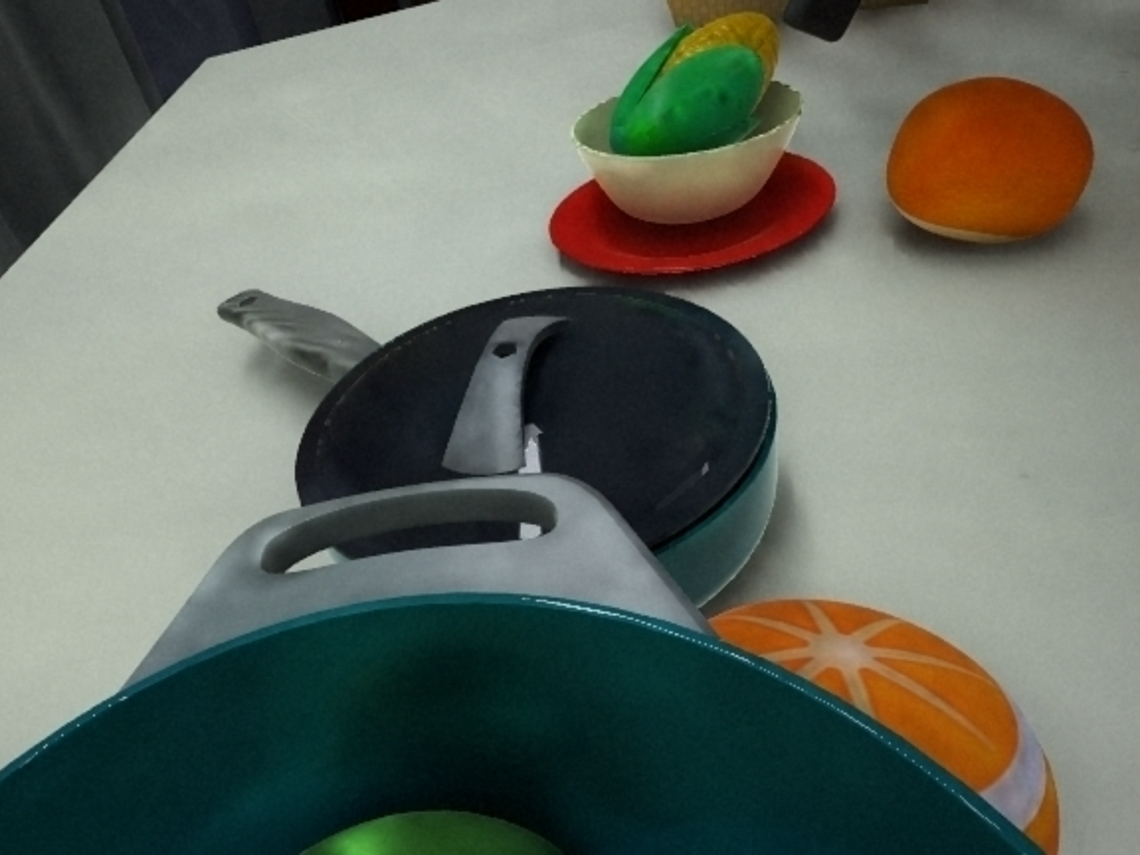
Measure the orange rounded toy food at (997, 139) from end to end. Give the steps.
Actual size ~ 5.0 cm
Edge pixels: (964, 241), (1018, 79)
Size in the image = sqrt((1018 - 964)**2 + (241 - 79)**2) = 171 px
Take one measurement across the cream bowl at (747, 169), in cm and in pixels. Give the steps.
Actual size ~ 6.7 cm
Edge pixels: (587, 166), (787, 145)
Size in the image = sqrt((787 - 587)**2 + (166 - 145)**2) = 201 px
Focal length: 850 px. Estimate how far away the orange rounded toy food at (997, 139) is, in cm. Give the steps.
Depth = focal length * actual size / size in the image = 850 * 5.0 / 171 = 24.9 cm
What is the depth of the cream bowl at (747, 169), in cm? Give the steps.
Depth = focal length * actual size / size in the image = 850 * 6.7 / 201 = 28.3 cm
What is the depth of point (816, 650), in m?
0.120
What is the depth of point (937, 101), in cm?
25.8
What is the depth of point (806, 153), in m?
0.349
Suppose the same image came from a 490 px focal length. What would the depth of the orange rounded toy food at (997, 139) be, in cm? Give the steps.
Depth = focal length * actual size / size in the image = 490 * 5.0 / 171 = 14.3 cm
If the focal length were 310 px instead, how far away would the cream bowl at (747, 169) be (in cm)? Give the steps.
Depth = focal length * actual size / size in the image = 310 * 6.7 / 201 = 10.3 cm
